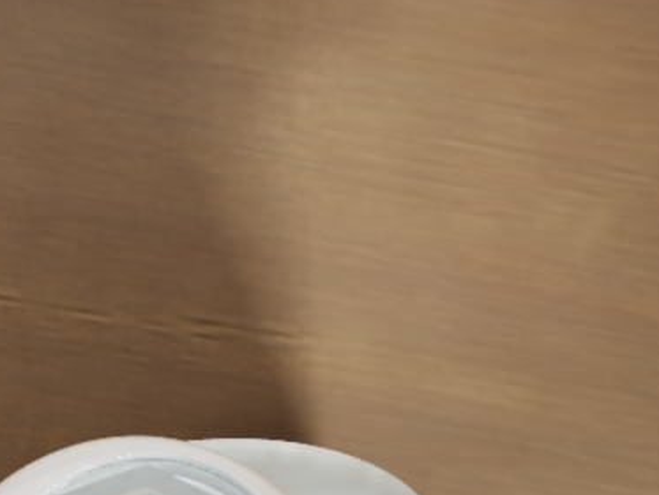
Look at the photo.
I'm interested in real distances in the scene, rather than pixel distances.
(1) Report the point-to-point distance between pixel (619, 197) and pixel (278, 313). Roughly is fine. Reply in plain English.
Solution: A string stretched from pixel (619, 197) to pixel (278, 313) would measure 7 cm.
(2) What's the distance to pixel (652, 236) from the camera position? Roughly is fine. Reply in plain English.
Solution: Relative to the camera, pixel (652, 236) sits at a depth of 25 cm.
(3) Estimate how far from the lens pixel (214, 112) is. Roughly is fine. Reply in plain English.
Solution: In this image, the depth of pixel (214, 112) is roughly 24 cm.
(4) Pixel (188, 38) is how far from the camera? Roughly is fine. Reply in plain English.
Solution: Pixel (188, 38) is at a depth of 25 cm.
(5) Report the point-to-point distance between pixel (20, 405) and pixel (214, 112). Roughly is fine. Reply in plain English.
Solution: The straight-line distance between pixel (20, 405) and pixel (214, 112) is 6 cm.
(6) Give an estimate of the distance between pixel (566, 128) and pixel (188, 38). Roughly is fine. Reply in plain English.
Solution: The 3D distance between pixel (566, 128) and pixel (188, 38) comes to 7 cm.
